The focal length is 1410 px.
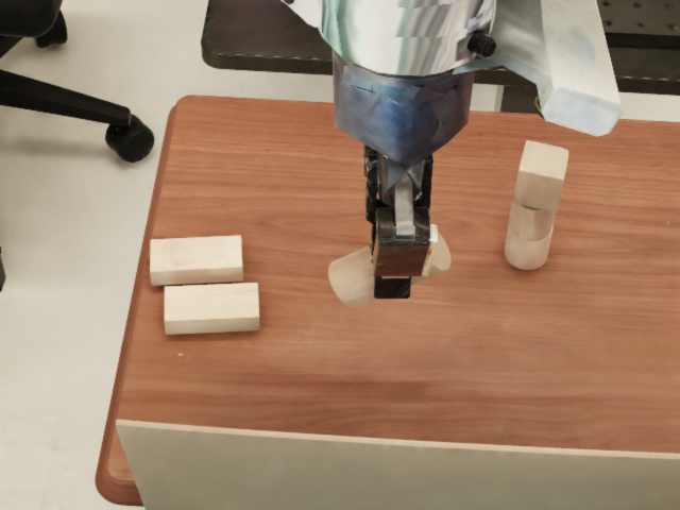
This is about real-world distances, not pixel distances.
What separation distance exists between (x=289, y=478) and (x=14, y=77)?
1382mm

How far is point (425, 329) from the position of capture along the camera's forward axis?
90.0cm

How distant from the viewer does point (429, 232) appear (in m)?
0.71

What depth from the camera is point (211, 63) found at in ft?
3.73

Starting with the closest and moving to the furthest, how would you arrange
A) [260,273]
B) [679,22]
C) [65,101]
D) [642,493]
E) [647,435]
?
[642,493], [647,435], [260,273], [679,22], [65,101]

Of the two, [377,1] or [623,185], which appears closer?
[377,1]

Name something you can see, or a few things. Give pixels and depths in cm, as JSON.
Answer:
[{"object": "wooden block", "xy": [181, 315], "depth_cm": 88.4}, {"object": "small cylinder", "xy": [532, 251], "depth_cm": 92.1}, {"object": "black seat", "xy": [119, 131], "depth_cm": 200.6}, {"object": "wooden cube", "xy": [528, 190], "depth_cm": 88.0}]

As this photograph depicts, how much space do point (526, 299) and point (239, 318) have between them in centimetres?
18.9

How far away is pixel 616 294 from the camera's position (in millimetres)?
923

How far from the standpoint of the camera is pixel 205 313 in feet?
2.90

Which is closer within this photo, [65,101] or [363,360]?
[363,360]

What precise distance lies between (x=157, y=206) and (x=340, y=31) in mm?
334

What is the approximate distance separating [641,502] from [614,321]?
0.704ft

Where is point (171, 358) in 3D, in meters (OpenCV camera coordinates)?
(-0.105, 0.065, 0.880)

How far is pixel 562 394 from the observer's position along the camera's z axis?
0.87 meters

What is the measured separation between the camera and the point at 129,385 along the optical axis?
86.6 centimetres

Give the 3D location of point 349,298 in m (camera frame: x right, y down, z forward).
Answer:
(0.005, 0.025, 0.822)

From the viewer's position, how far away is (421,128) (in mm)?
704
